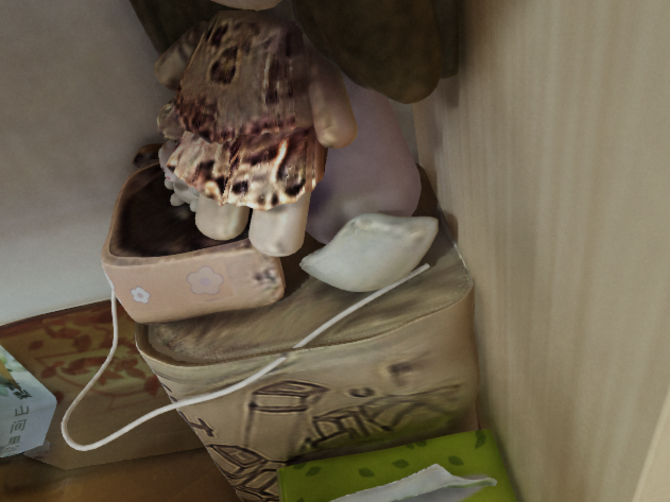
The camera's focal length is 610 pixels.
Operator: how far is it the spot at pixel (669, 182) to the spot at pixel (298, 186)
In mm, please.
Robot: 187
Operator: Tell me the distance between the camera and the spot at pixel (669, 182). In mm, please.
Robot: 115
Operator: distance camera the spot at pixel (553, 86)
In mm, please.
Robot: 162
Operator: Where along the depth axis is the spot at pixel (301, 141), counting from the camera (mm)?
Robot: 285
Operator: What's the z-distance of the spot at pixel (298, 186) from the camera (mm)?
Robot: 283
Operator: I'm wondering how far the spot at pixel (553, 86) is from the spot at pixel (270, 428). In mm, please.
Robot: 295
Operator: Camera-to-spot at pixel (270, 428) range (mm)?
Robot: 390
